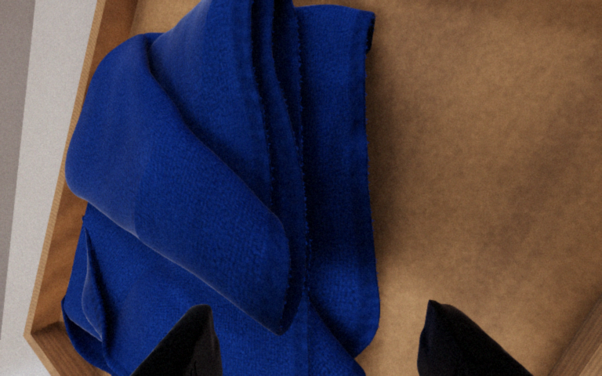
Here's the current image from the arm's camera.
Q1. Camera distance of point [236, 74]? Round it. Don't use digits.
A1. Four inches

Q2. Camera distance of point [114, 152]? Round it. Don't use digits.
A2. Five inches

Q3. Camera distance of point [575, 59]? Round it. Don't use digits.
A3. Four inches

